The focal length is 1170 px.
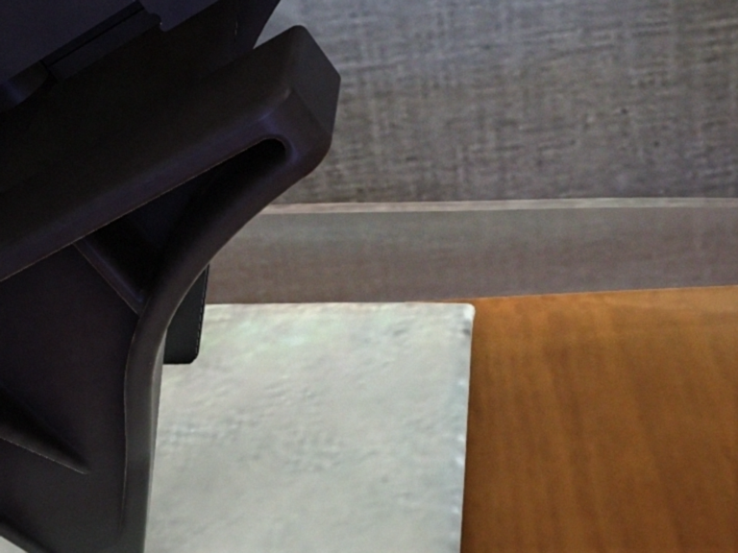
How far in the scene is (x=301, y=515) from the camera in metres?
0.231

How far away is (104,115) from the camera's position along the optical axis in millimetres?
233

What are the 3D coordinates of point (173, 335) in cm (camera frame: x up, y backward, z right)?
(-1.3, -26.3, -4.4)

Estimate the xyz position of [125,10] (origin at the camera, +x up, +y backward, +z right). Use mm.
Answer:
(41, -180, -37)

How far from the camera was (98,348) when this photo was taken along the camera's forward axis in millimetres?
179

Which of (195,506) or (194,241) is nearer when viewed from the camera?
(194,241)

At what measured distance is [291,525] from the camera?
0.229 meters

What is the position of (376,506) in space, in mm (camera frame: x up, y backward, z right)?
(-45, -229, 1)

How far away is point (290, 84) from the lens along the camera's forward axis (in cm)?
13.5

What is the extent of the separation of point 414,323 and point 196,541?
0.074m

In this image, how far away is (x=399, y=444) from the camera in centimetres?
24.2

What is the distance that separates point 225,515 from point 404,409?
44 millimetres

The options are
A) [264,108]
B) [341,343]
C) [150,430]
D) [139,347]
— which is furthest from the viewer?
[341,343]

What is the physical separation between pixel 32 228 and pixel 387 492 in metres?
0.109

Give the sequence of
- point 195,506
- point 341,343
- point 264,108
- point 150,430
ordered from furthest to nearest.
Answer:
point 341,343
point 195,506
point 150,430
point 264,108

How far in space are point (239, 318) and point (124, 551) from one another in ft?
0.259

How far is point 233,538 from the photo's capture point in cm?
22.9

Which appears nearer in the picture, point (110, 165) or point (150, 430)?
point (110, 165)

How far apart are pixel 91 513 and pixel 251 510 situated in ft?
0.128

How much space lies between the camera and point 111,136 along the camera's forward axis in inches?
6.10

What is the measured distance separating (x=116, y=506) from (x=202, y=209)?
74mm

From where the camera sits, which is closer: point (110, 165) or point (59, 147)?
point (110, 165)

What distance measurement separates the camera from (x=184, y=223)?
158 mm
